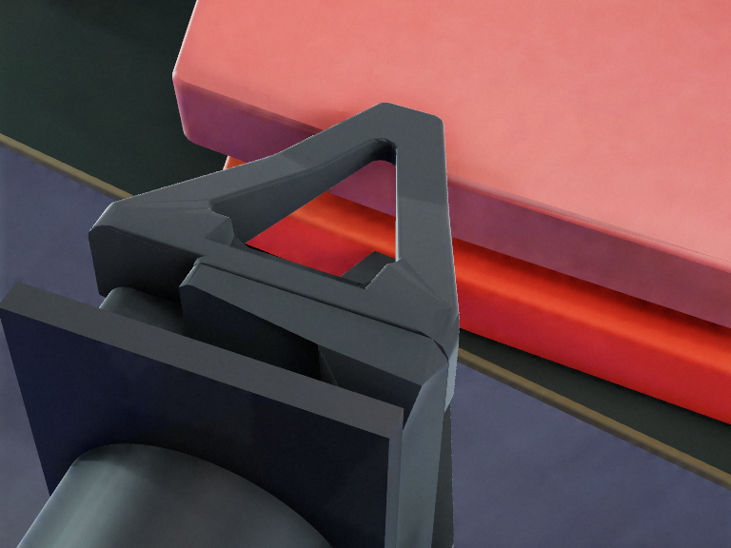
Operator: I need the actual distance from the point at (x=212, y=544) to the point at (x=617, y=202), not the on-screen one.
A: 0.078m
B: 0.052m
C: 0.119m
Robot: C
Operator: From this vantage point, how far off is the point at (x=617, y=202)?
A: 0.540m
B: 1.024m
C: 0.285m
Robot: C
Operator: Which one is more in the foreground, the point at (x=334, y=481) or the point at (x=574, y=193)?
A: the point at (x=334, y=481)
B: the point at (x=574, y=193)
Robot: A
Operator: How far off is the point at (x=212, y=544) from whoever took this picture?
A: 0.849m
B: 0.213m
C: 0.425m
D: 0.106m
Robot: B
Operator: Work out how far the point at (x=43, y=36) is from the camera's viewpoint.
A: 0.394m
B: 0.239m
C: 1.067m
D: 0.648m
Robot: A
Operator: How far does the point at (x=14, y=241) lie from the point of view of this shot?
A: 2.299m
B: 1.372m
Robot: B
